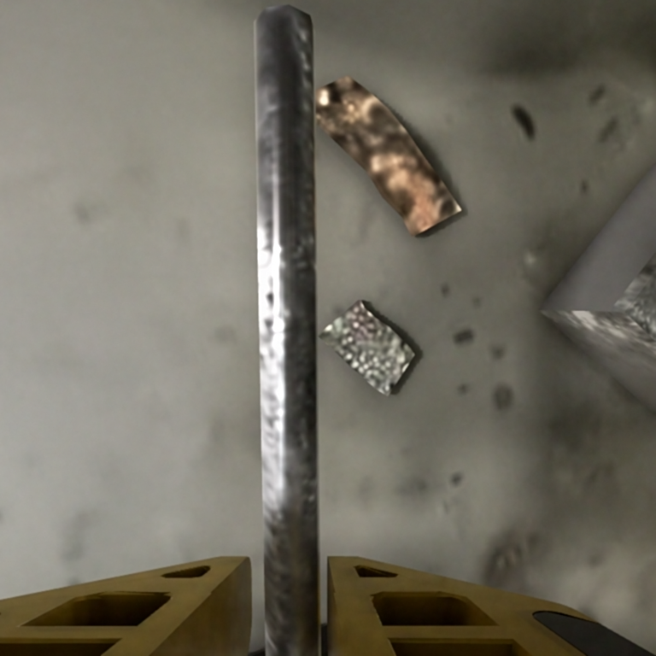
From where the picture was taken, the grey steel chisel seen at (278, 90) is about 5.8 cm away.
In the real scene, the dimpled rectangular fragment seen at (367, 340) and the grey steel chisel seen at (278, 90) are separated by 9.2 cm, point to point.
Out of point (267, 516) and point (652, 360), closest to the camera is point (267, 516).
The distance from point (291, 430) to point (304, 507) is 1.2 cm.
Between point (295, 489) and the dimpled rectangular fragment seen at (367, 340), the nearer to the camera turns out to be point (295, 489).
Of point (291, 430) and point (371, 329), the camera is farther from point (371, 329).
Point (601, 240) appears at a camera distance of 15.2 cm.
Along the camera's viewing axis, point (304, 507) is 6.2 cm out.
